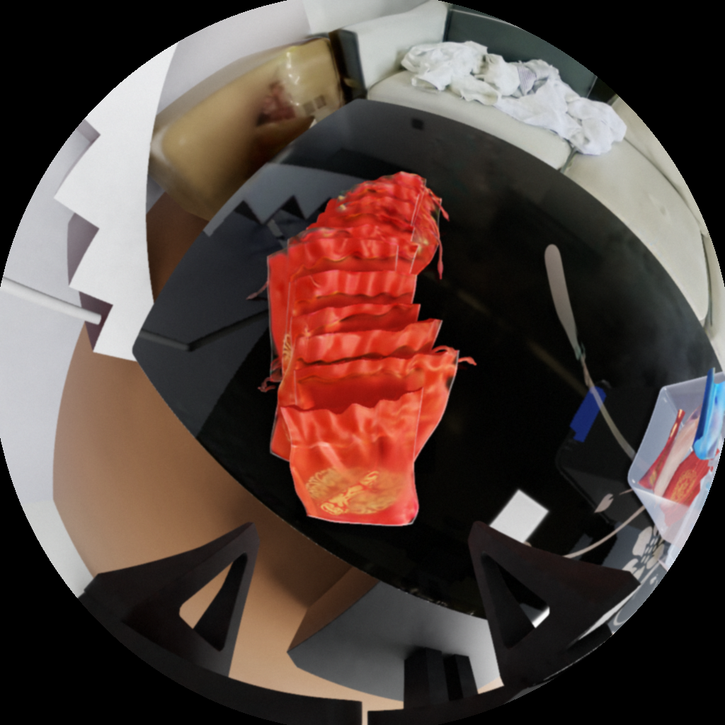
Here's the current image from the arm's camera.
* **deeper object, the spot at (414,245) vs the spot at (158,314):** the spot at (158,314)
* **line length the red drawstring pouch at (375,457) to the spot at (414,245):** 16.3 cm
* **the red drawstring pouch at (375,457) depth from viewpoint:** 17.2 cm
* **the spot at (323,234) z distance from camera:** 16.9 cm
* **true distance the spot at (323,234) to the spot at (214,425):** 21.7 cm
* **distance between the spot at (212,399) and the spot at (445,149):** 44.2 cm
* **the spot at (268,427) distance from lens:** 22.8 cm
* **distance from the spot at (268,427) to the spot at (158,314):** 23.6 cm
